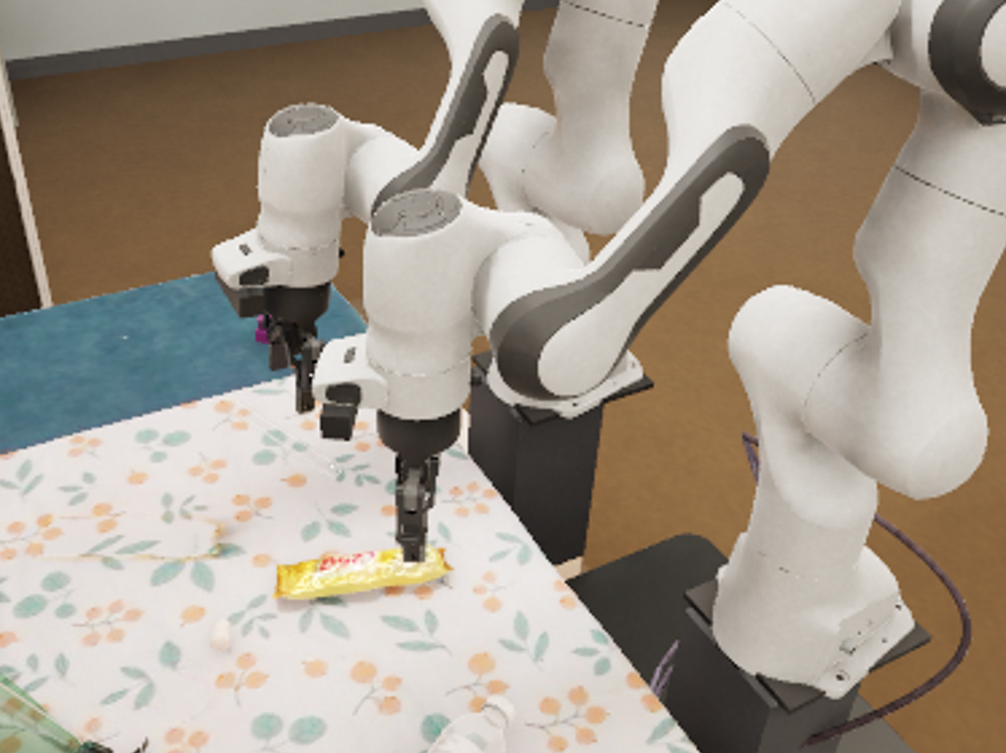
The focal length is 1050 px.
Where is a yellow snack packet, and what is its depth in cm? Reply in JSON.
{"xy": [388, 560], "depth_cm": 116.5}
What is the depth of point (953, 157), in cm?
83.9
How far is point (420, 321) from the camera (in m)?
0.812
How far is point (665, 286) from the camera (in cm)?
77.9
